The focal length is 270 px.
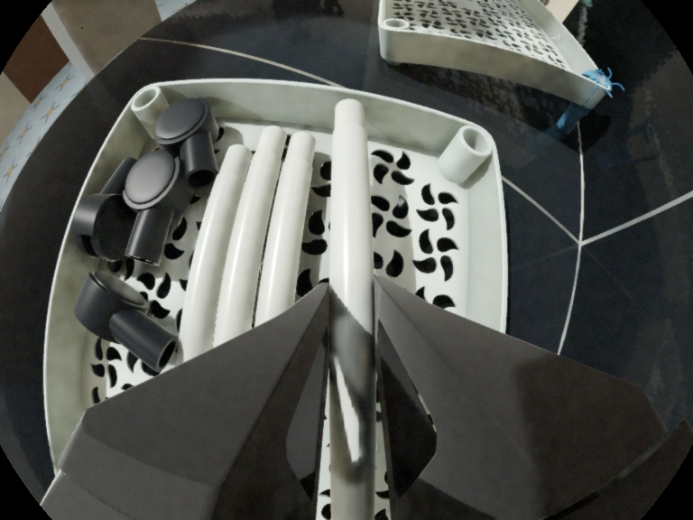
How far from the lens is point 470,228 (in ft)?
0.423

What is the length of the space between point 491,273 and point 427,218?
0.048 m

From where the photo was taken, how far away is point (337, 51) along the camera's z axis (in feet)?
0.553

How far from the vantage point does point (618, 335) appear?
9.0 centimetres

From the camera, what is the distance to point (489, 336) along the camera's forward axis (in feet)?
0.108

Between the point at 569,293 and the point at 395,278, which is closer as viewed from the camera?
the point at 395,278

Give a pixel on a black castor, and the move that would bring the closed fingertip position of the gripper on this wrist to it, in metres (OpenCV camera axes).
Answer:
(158, 168), offset (-0.087, -0.053, 0.008)

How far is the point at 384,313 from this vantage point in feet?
0.207

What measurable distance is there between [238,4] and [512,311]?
0.379 meters

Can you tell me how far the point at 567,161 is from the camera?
0.174 meters

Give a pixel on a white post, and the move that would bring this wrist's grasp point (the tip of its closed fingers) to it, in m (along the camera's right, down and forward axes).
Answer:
[349,133], offset (-0.001, -0.061, 0.007)

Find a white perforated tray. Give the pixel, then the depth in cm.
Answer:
[414,46], 14.3 cm

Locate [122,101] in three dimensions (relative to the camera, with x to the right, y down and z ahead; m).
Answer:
(-0.183, -0.129, 0.140)

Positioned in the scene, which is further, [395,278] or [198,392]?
[395,278]

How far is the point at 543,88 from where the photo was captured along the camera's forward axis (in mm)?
144

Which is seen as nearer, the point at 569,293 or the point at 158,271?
the point at 158,271

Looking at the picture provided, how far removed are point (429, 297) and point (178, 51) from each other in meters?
0.281

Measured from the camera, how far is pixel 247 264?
0.328 ft

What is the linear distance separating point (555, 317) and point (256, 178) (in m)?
0.190

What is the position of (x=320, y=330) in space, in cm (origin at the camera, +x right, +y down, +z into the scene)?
(-0.6, 1.6, 6.1)
